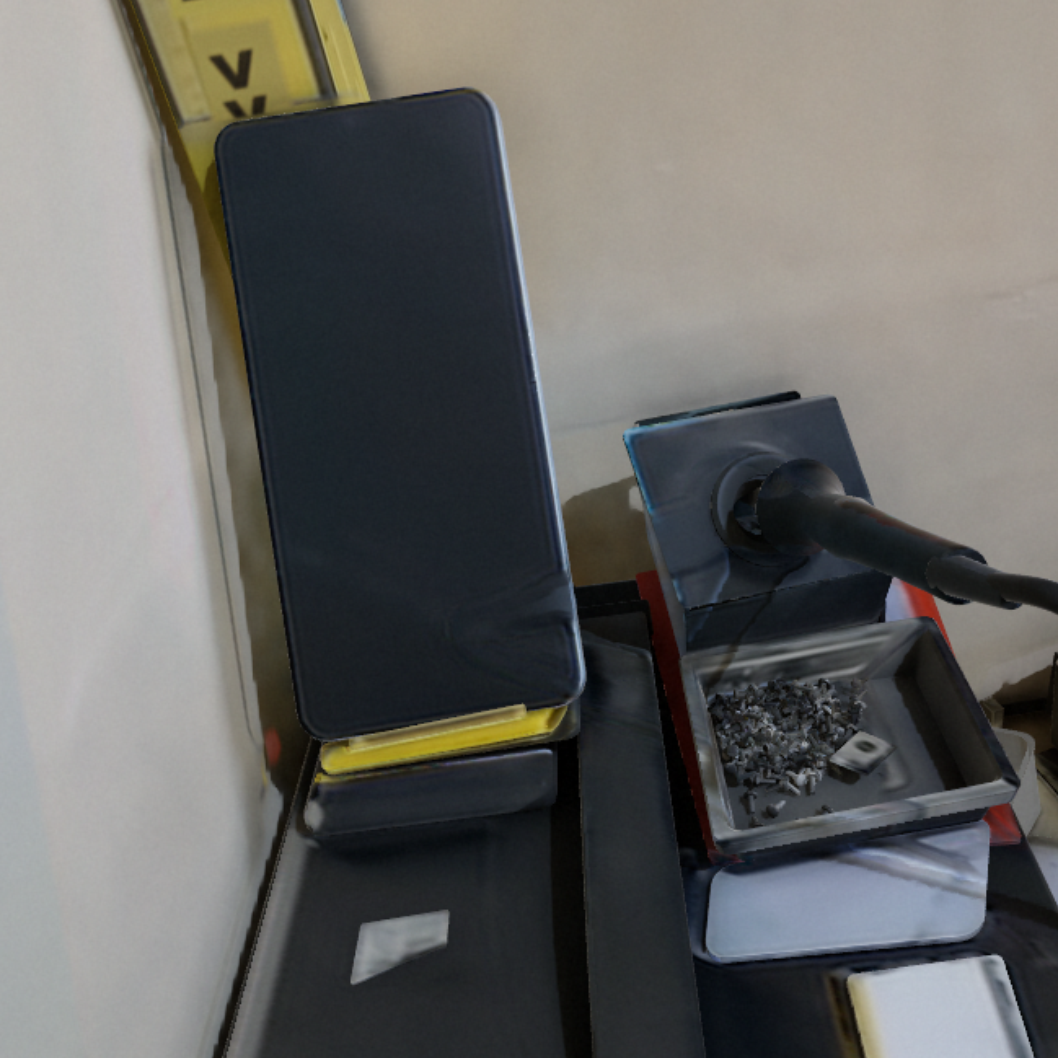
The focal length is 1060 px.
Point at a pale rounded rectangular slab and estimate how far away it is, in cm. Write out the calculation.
Pixel: (745, 921)
Opposite edges: (707, 926), (987, 878)
Apparent span = √((987 - 707)² + (926 - 878)²) = 284 px
Actual span ≈ 7.0 cm
Distance from the camera = focal length · actual span / apparent span = 1060 · 7.0 / 284 = 26.1 cm
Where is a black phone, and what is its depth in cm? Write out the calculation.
Pixel: (437, 302)
Opposite edges: (352, 104), (445, 718)
Apparent span = √((445 - 352)² + (718 - 104)²) = 621 px
Actual span ≈ 17.2 cm
Distance from the camera = focal length · actual span / apparent span = 1060 · 17.2 / 621 = 29.4 cm
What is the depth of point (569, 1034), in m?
0.24
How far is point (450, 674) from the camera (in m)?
0.29
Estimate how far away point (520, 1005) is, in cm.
24.8
